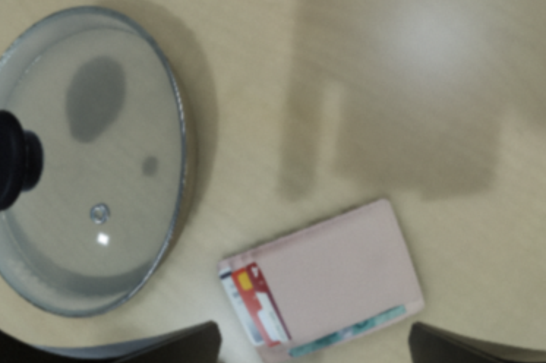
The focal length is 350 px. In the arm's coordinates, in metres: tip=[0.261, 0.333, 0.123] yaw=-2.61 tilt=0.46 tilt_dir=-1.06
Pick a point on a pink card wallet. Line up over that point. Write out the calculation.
Pink card wallet: pixel (347, 289)
Spot straight below the gripper: (315, 276)
Gap right in the picture ≈ 0.019 m
Gap up in the picture ≈ -0.008 m
Picture right, in the arm's axes = (cos(yaw), sin(yaw)) = (cos(-2.61), sin(-2.61)) = (-0.862, -0.507)
Picture up, in the arm's axes = (-sin(yaw), cos(yaw)) = (0.507, -0.862)
Move = gap right × picture right + gap up × picture up = 0.019 × (-0.862, -0.507) + (-0.008) × (0.507, -0.862) = (-0.020, -0.003) m
Goal = tip + move = (0.261, 0.333) + (-0.020, -0.003) = (0.241, 0.330) m
Distance to move = √((-0.020)² + (-0.003)²) = 0.02022 m
Already lined up (within 0.02 m)? 0.02022 ≥ 0.02, so no
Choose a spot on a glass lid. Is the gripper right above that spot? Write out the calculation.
Glass lid: pixel (46, 215)
Spot straight below the gripper: (315, 276)
Gap right in the picture ≈ -0.153 m
Gap up in the picture ≈ 0.039 m
Picture right, in the arm's axes = (cos(yaw), sin(yaw)) = (cos(-2.61), sin(-2.61)) = (-0.862, -0.507)
Picture up, in the arm's axes = (-sin(yaw), cos(yaw)) = (0.507, -0.862)
Move = gap right × picture right + gap up × picture up = -0.153 × (-0.862, -0.507) + 0.039 × (0.507, -0.862) = (0.152, 0.044) m
Goal = tip + move = (0.261, 0.333) + (0.152, 0.044) = (0.413, 0.377) m
Distance to move = √(0.152² + 0.044²) = 0.158 m
Lined up (within 0.02 m)? 0.158 ≥ 0.02, so no
